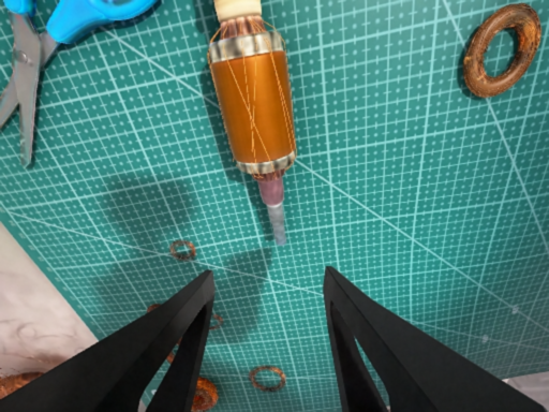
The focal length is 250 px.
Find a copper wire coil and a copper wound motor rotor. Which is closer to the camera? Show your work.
Copper wire coil: at (479, 42), depth ~ 11.5 cm
Copper wound motor rotor: at (243, 40), depth ~ 9.3 cm
Compare the depths: 9.3 < 11.5
Closer to the camera: copper wound motor rotor
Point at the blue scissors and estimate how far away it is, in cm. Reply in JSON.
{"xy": [83, 16], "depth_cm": 10.9}
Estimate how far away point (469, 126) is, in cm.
13.6
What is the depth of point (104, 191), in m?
0.155
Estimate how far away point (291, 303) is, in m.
0.200
